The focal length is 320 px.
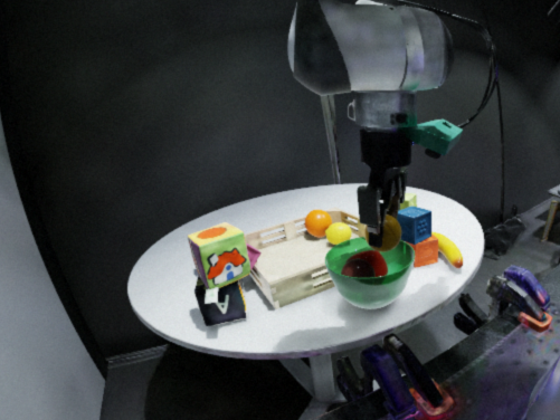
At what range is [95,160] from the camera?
1249mm

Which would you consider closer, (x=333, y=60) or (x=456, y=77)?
(x=333, y=60)

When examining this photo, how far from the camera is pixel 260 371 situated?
134.0 cm

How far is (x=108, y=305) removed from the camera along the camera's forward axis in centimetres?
141.1

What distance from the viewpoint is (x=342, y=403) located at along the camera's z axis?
1.076 metres

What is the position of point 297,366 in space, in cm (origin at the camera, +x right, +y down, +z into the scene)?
(8.1, 69.4, 129.9)

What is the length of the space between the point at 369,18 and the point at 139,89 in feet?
4.097

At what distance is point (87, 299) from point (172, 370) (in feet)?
1.842

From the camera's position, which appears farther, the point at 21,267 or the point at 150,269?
the point at 21,267

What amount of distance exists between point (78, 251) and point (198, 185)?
2.203 ft

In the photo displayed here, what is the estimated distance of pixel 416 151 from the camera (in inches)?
68.29

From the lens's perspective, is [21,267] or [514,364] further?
[21,267]

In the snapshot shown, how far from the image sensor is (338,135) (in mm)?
1541

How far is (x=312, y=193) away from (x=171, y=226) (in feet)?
2.181

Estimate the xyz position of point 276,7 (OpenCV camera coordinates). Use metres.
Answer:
(-0.012, -0.970, 1.320)

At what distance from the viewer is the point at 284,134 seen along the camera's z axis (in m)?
1.486

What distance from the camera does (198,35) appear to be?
1.255 m
